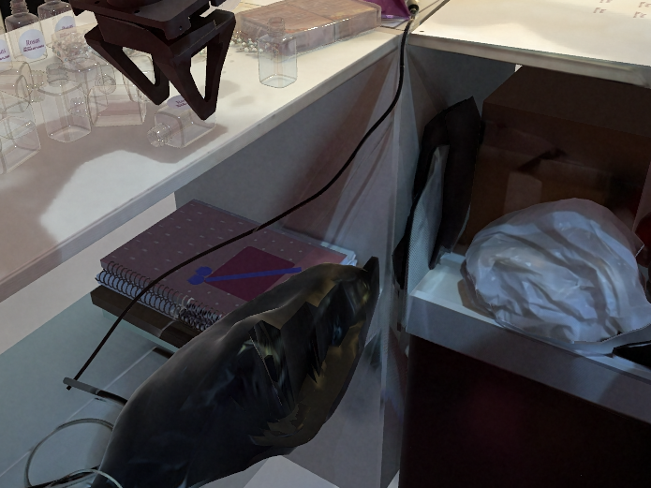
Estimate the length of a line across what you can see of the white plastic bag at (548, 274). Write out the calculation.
Real size ≈ 18.9 cm
Endpoints: (474, 283), (636, 265)
Size in the image = √((636 − 474)² + (283 − 265)²) = 163 px
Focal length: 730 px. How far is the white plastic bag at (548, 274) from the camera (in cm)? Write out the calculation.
Depth = focal length × real size ÷ size in the image = 730 × 18.9 ÷ 163 = 84.6 cm
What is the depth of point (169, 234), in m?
1.024
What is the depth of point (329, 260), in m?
0.959
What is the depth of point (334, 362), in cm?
68.8
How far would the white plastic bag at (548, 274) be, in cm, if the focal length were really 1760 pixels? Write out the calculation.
Depth = focal length × real size ÷ size in the image = 1760 × 18.9 ÷ 163 = 204.1 cm
